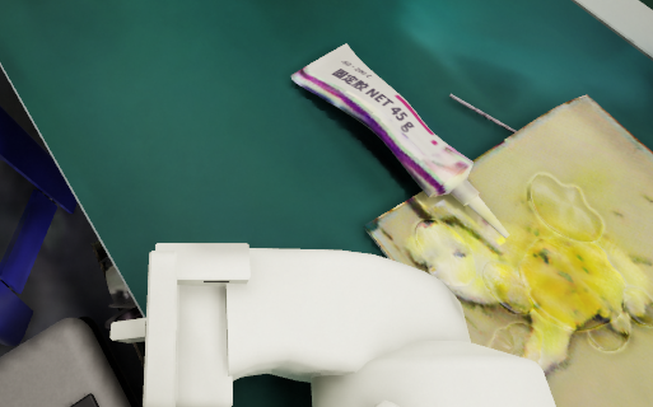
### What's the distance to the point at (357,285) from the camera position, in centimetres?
It's about 21.3 centimetres away.

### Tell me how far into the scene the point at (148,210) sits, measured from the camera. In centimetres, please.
28.6 centimetres or so.

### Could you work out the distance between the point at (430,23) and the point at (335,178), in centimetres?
Best guess: 16.0 centimetres.

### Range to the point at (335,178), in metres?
It's about 0.325 metres away.

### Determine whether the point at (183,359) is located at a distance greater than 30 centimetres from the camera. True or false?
False

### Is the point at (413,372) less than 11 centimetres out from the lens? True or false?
False

